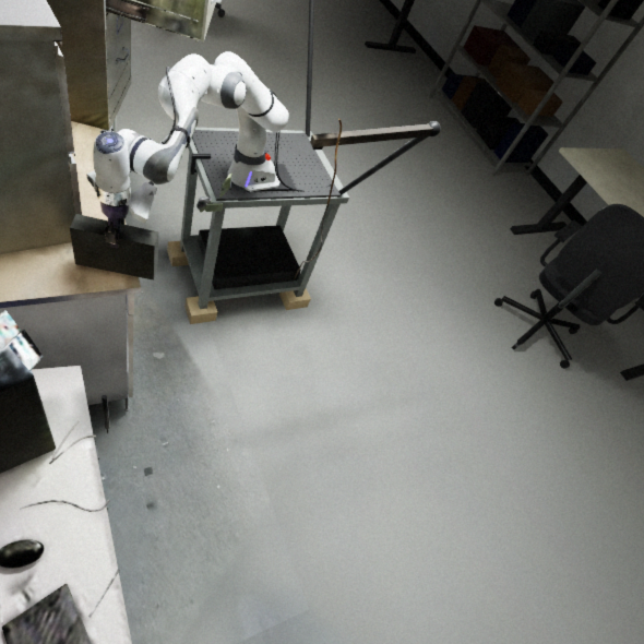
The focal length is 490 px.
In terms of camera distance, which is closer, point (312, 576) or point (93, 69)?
point (93, 69)

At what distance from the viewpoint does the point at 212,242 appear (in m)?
2.221

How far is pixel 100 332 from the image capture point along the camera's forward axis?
1720mm

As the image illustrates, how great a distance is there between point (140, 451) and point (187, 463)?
0.210m

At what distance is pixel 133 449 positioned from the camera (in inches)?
84.50

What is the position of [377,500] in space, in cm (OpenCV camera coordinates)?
(26.4, 85.6, 234.6)

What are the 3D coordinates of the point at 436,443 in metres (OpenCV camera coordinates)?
(0.612, 0.654, 2.637)

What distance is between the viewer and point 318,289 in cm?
304.0

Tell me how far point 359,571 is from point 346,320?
137.7 cm

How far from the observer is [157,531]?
1.985 metres

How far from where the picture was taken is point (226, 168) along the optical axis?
6.996 feet

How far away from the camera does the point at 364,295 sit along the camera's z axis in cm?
313.2

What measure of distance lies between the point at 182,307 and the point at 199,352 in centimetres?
29.5

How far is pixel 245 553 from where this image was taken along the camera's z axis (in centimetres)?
203.2

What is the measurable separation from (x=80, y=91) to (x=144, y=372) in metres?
1.228

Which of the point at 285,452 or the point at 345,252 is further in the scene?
the point at 345,252

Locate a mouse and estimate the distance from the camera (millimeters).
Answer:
(9,560), 1220 millimeters

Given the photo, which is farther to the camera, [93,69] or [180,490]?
[180,490]
